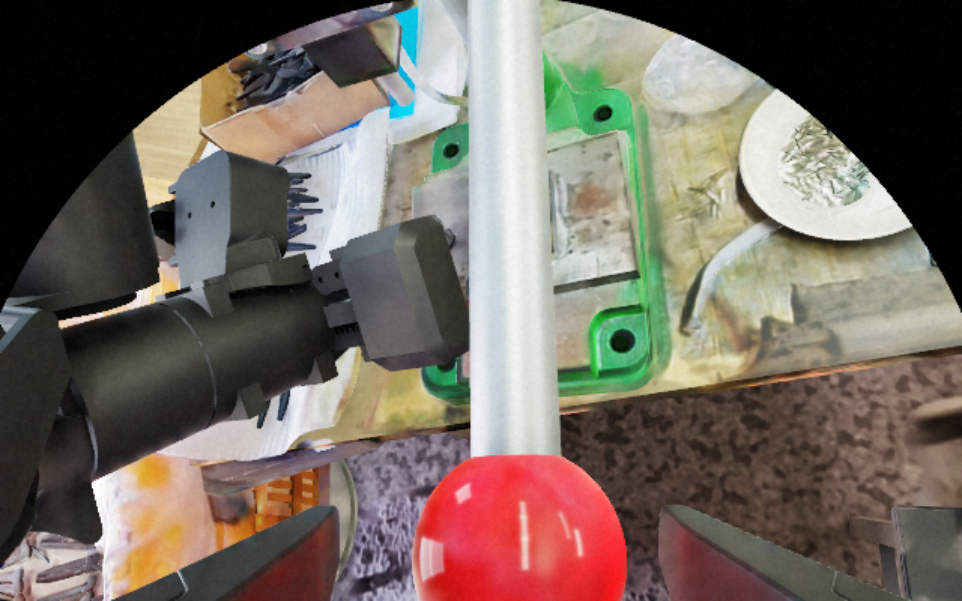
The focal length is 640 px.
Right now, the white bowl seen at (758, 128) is 14.8 inches from the gripper tips.
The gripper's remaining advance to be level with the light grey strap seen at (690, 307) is 11.4 inches.
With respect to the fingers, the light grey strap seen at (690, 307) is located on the right.
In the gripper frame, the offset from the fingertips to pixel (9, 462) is 5.4 inches to the left, 0.5 inches down and 2.6 inches forward.
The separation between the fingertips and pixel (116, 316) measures 7.7 inches.
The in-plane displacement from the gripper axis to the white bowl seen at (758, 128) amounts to 6.9 inches to the right and 4.5 inches up.
